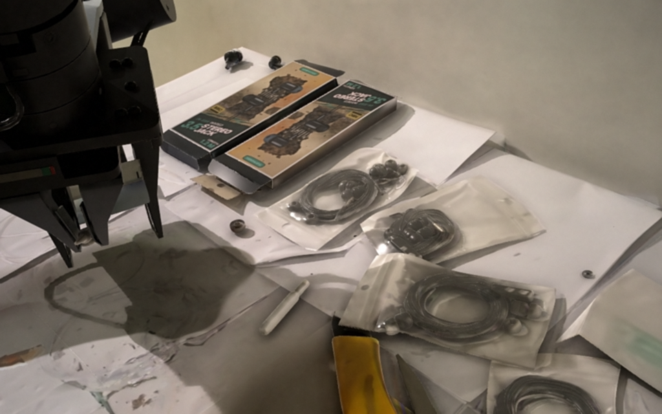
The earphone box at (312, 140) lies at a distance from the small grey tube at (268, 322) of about 24cm.
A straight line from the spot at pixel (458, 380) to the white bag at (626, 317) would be 12cm long.
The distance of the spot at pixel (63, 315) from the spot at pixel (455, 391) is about 31cm.
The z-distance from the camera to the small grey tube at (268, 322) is 57cm.
